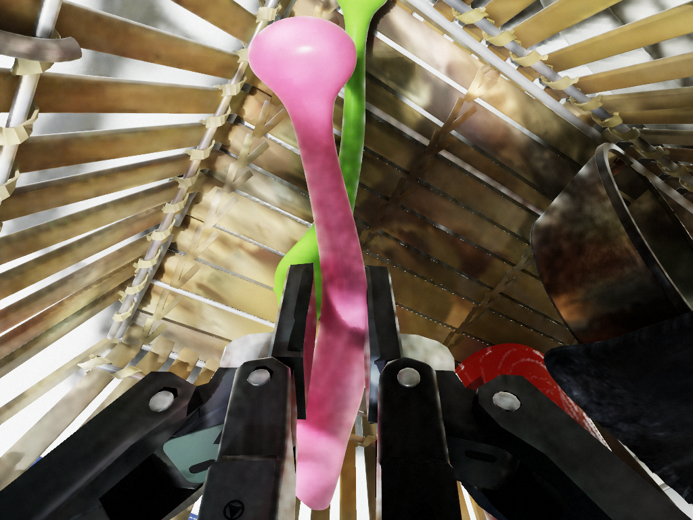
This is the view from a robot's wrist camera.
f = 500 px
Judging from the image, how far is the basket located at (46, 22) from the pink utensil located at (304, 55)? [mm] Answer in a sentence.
I'd say 47 mm.
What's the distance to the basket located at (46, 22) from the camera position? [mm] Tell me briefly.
Estimated at 91 mm.
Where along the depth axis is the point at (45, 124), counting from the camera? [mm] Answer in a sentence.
The depth is 182 mm.
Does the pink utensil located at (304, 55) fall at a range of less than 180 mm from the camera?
yes
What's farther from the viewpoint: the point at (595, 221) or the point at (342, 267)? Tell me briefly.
The point at (595, 221).
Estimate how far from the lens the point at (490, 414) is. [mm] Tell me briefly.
Approximately 93 mm.
